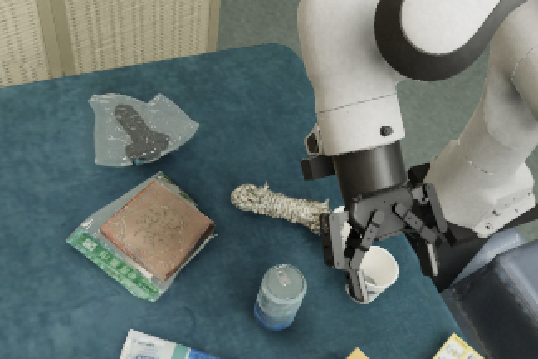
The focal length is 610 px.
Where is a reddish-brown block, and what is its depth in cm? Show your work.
Position in the image: (166, 226)
Edge pixels: (107, 273), (184, 191)
Size in pixels = √((184 - 107)² + (273 - 191)²) = 112 px
Actual size ≈ 18.6 cm
Distance from the camera = focal length × actual size / size in pixels = 610 × 18.6 / 112 = 101.3 cm
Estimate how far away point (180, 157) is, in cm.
110.8
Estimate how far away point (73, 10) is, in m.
1.52
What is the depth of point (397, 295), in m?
1.02
